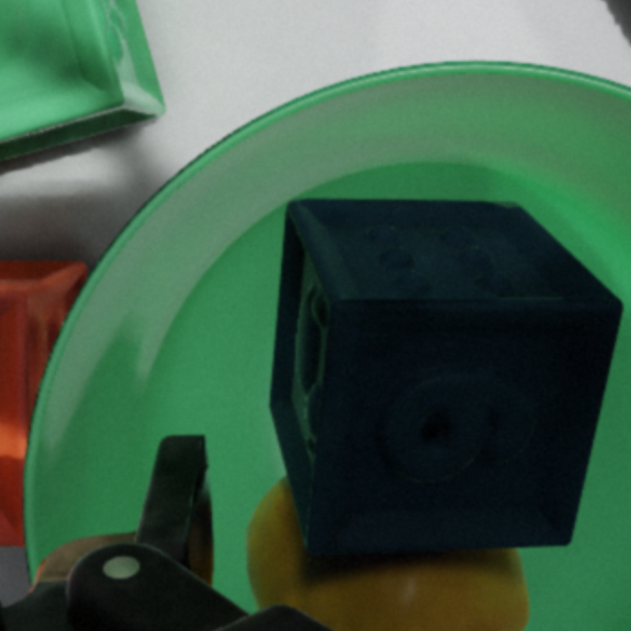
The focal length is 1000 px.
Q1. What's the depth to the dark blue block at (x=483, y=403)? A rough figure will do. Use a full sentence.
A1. The range from the camera to the dark blue block at (x=483, y=403) is 0.19 m.

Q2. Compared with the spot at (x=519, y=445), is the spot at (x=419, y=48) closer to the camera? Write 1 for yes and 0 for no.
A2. 0

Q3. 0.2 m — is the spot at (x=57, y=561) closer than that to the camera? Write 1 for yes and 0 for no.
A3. 1

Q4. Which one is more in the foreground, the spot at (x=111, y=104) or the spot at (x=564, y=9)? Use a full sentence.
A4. From the camera's viewpoint, the closer of the spot at (x=111, y=104) and the spot at (x=564, y=9) is the spot at (x=111, y=104).

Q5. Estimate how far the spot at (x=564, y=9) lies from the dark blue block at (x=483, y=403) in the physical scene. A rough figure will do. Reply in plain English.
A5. Straight-line distance, the dark blue block at (x=483, y=403) to the spot at (x=564, y=9): 0.11 m.

